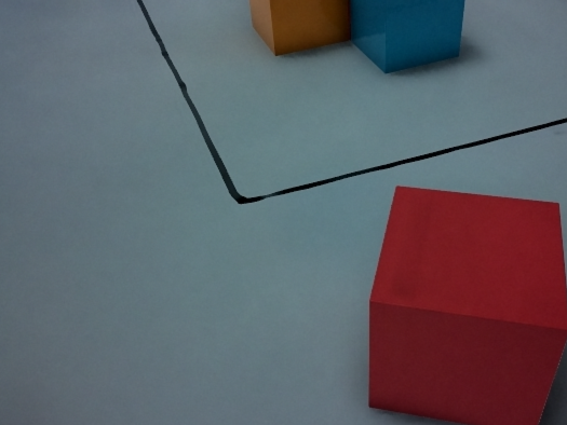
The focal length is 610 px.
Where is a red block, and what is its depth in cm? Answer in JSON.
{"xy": [499, 306], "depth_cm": 12.4}
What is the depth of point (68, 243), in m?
0.204
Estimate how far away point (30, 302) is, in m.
0.184
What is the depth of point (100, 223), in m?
0.211
